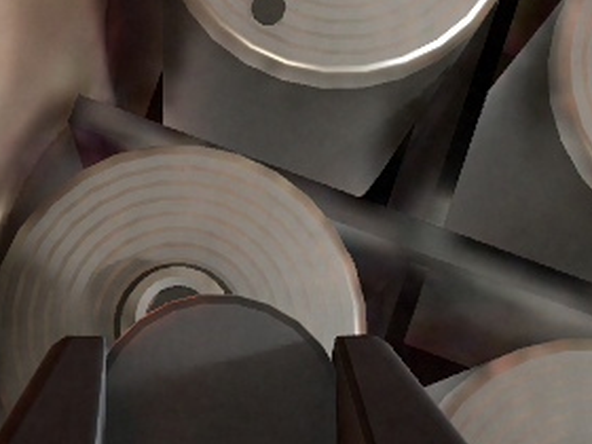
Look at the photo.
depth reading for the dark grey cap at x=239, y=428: 4 inches
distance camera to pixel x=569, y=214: 6 inches
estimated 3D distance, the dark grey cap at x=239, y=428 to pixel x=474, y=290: 3 inches
